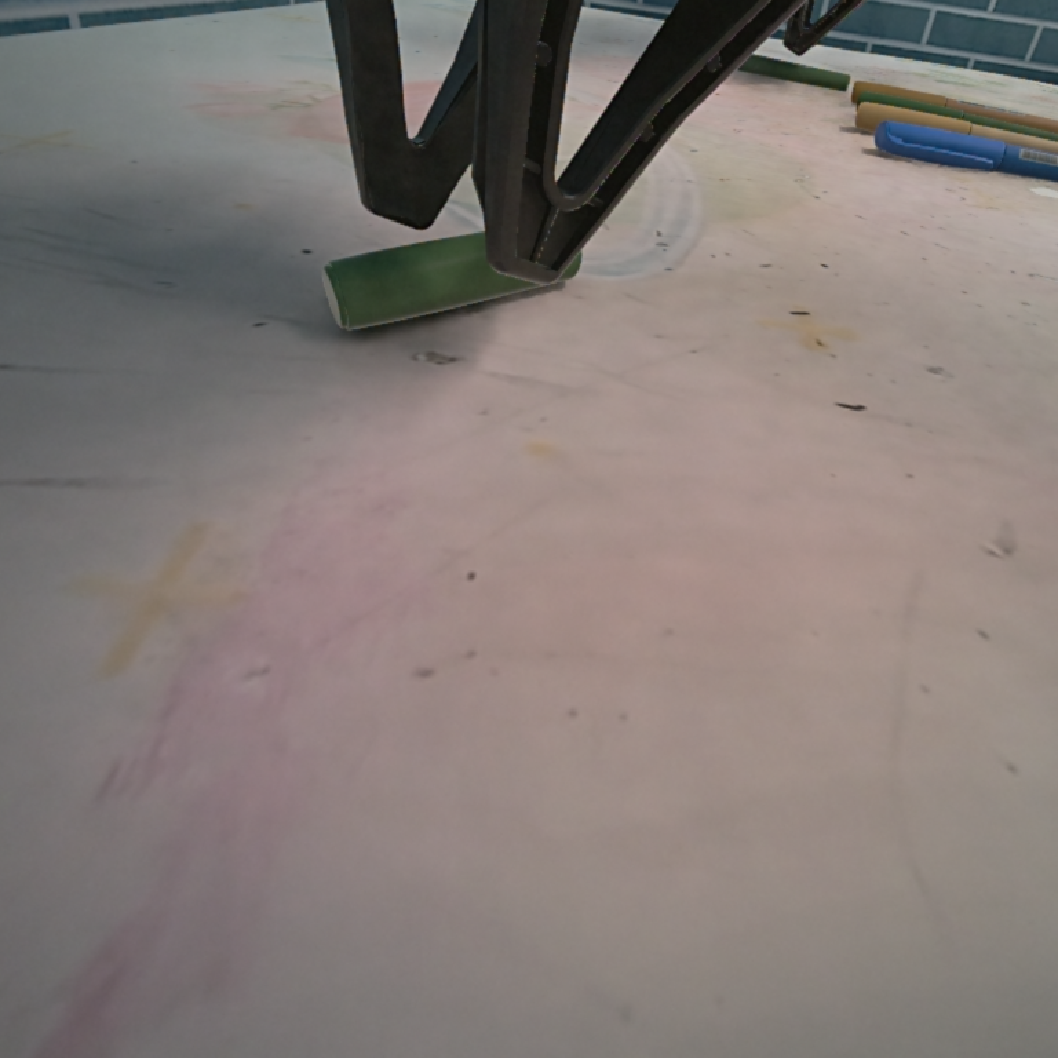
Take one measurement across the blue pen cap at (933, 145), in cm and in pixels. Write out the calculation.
Actual size ≈ 5.9 cm
Endpoints: (874, 134), (1002, 159)
Apparent size = √((1002 − 874)² + (159 − 134)²) = 130 px
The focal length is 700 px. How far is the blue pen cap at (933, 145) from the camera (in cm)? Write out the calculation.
Depth = focal length × actual size ÷ apparent size = 700 × 5.9 ÷ 130 = 31.8 cm
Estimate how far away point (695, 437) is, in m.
0.120
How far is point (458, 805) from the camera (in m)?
0.066
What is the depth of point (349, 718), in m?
0.071
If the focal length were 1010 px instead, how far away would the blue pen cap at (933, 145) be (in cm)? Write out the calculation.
Depth = focal length × actual size ÷ apparent size = 1010 × 5.9 ÷ 130 = 45.8 cm
